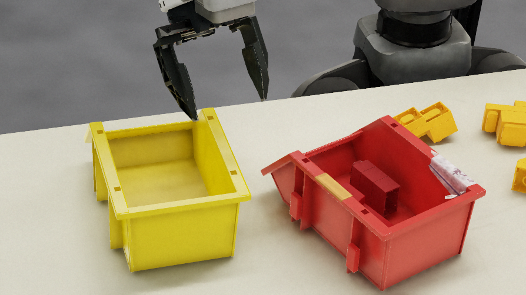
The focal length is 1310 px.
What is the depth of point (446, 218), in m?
1.18
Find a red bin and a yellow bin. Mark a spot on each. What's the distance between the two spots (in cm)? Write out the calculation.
Red bin: pixel (426, 242), depth ≈ 118.2 cm
Yellow bin: pixel (182, 173), depth ≈ 129.8 cm
Difference across the image ≈ 23.8 cm
Depth difference = 129.8 − 118.2 = 11.6 cm
Straight-line distance = √(difference across the image² + depth difference²) = √(23.8² + 11.6²) = 26.5 cm
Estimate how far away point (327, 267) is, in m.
1.20
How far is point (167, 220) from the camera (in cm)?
115.7
